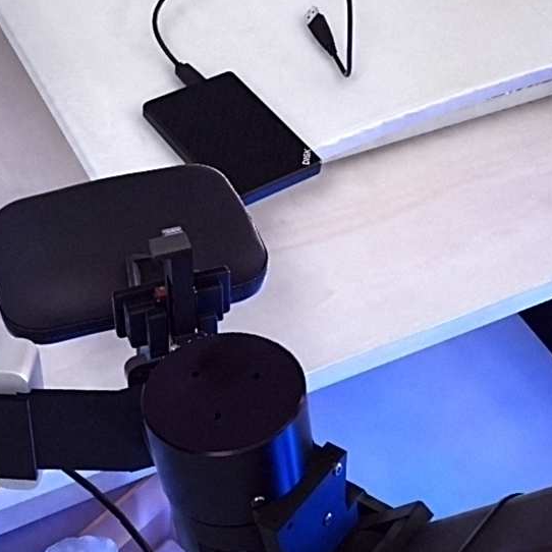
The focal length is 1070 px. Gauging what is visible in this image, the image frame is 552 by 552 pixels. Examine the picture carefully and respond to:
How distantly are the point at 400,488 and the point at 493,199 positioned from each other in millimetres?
766

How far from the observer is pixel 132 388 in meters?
0.486

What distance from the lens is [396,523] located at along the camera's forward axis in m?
0.397

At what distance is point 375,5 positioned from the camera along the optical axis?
0.900 m

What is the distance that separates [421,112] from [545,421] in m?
0.921

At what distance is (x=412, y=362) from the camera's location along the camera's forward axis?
1673 mm

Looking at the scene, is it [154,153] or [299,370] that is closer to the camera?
[299,370]

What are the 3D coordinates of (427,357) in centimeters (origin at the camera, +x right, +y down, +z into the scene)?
(23.6, 12.8, 168.1)

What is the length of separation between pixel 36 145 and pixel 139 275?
1.038ft

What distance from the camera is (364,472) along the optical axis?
1535 millimetres

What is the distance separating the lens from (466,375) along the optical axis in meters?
1.666

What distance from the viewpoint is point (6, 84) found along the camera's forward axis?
2.883ft

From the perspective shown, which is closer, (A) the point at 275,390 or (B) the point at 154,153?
(A) the point at 275,390

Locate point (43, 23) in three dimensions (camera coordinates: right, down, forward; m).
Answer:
(-0.186, -0.201, 0.838)

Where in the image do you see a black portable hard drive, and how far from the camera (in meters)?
(245,153), 0.744 meters

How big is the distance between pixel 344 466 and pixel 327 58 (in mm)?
496

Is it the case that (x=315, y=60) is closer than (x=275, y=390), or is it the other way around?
(x=275, y=390)

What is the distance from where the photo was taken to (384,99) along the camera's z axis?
2.689ft
